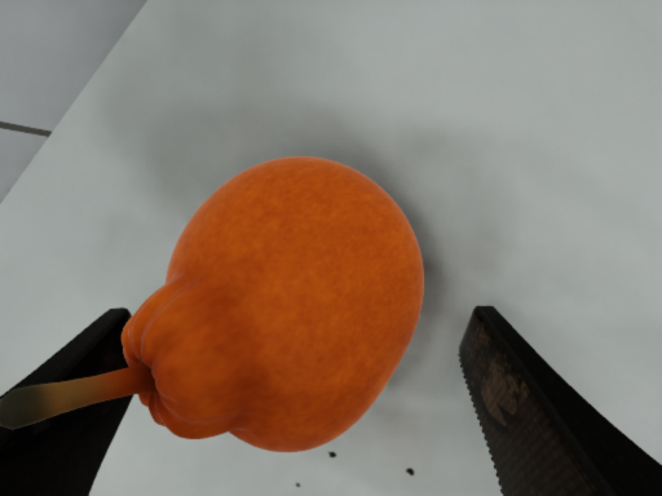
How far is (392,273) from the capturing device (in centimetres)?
8.5

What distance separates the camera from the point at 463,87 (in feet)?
0.357

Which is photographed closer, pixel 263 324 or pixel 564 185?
pixel 263 324

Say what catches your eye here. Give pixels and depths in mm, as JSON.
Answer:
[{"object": "orange", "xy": [270, 274], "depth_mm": 72}]

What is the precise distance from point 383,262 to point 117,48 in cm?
17.2

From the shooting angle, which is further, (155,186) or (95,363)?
(155,186)

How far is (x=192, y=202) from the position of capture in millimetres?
158

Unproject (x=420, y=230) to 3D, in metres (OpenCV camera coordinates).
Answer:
(0.034, -0.007, 0.122)

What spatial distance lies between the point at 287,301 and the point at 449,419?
3.96 inches

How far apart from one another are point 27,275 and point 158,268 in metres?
0.119

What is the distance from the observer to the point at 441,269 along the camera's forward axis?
0.122 metres

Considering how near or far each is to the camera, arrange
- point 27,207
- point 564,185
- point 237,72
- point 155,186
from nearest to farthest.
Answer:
point 564,185 → point 237,72 → point 155,186 → point 27,207

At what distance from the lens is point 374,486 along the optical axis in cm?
14.9

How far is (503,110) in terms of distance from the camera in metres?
0.106

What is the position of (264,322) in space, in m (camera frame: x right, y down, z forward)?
(-0.014, 0.016, 0.069)

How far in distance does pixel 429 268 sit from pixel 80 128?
19.5cm

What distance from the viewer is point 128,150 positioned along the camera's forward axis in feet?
0.546

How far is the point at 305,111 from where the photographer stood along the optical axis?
13.0cm
